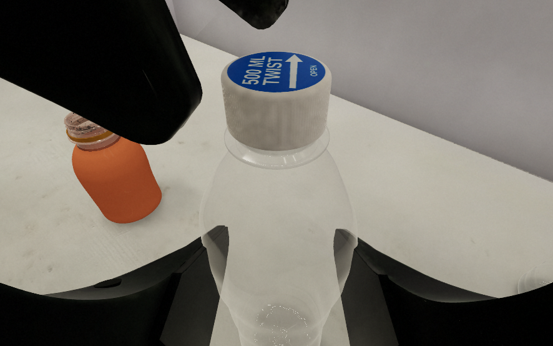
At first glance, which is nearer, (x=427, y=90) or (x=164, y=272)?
(x=164, y=272)

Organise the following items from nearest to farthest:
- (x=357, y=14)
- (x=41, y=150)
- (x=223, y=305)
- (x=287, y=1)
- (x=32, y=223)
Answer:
(x=287, y=1) → (x=223, y=305) → (x=32, y=223) → (x=41, y=150) → (x=357, y=14)

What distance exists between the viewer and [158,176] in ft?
1.194

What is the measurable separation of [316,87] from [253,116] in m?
0.017

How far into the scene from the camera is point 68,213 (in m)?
0.320

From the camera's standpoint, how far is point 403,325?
0.207ft

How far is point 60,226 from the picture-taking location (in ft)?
1.005

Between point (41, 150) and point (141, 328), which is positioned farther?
point (41, 150)

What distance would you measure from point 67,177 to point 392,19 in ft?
1.661

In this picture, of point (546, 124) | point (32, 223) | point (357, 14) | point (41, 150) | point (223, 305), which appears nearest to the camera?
point (223, 305)

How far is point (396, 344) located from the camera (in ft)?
0.203

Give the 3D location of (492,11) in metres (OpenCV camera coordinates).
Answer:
(0.265, -0.198, 0.335)

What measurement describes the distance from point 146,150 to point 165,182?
7.9 cm

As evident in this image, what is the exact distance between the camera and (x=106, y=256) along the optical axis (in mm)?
280

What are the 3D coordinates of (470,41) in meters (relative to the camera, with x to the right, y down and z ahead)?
(0.259, -0.175, 0.364)

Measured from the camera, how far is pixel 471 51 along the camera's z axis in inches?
14.51

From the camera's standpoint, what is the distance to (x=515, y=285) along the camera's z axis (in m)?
0.255

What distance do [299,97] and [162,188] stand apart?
12.68 inches

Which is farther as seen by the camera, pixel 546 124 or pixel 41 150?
pixel 41 150

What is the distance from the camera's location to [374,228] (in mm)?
303

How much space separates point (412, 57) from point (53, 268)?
52.5 centimetres

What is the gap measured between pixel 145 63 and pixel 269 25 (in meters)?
0.070

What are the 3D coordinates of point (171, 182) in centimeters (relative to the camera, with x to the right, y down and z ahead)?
(-13.3, 1.2, 35.6)
